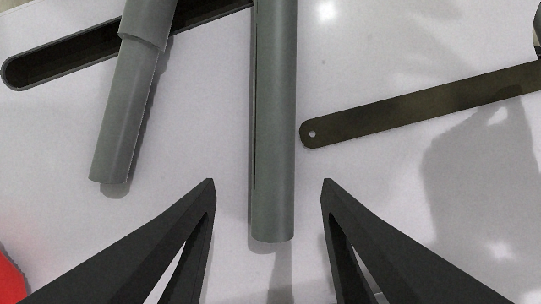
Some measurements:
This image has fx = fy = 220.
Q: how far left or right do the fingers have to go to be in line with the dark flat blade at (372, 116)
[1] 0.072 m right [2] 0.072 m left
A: 1
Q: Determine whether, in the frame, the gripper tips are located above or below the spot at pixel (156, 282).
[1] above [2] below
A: 1
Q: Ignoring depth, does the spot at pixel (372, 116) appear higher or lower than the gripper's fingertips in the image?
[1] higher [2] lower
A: 1
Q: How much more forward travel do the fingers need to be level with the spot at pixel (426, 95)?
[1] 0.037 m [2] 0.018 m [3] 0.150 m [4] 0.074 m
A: 4
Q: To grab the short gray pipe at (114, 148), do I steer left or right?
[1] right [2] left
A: 2
